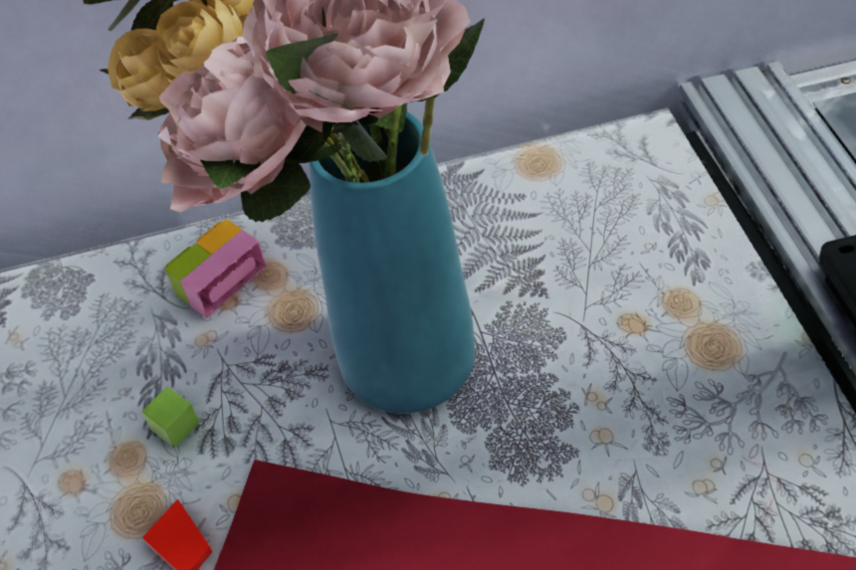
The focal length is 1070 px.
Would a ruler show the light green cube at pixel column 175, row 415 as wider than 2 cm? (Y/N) Y
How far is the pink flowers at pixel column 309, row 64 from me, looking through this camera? about 40.3 cm
